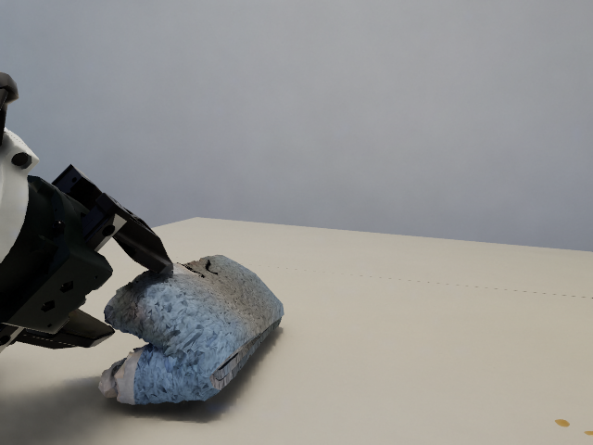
Pick the nearer of the surface at (527, 64) and the blue rag at pixel (219, 321).
=> the blue rag at pixel (219, 321)
Pick the nearer of the surface at (224, 258) and the surface at (450, 386).
=> the surface at (450, 386)
What is the depth value of the surface at (499, 128)?
=> approximately 155 centimeters
Give an estimate of the distance between the surface at (499, 128) and the blue rag at pixel (219, 321).
=> approximately 151 centimeters
